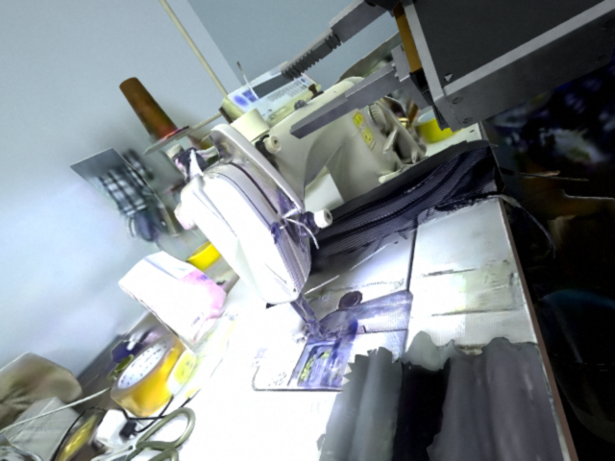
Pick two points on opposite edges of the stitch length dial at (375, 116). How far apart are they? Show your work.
Physical size ≈ 4.5 cm
Opposite edges: (370, 106), (381, 129)
Size in the image = sqrt((381 - 370)^2 + (129 - 106)^2) = 25 px
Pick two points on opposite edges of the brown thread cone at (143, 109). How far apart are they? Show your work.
Physical size ≈ 4.8 cm
Opposite edges: (136, 114), (156, 101)
Size in the image = sqrt((156 - 136)^2 + (114 - 101)^2) = 24 px
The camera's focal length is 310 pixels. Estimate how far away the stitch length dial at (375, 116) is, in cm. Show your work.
Distance from the camera = focal length * physical size / size in the image = 310 * 4.5 / 25 = 55.8 cm
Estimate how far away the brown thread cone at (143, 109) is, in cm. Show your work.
Distance from the camera = focal length * physical size / size in the image = 310 * 4.8 / 24 = 62.0 cm
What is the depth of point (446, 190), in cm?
43.1
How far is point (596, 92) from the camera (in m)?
0.72
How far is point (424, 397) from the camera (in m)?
0.23
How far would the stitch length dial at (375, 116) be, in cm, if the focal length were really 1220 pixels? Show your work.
Distance from the camera = focal length * physical size / size in the image = 1220 * 4.5 / 25 = 219.6 cm
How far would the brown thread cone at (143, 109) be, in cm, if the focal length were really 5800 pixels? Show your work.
Distance from the camera = focal length * physical size / size in the image = 5800 * 4.8 / 24 = 1160.0 cm
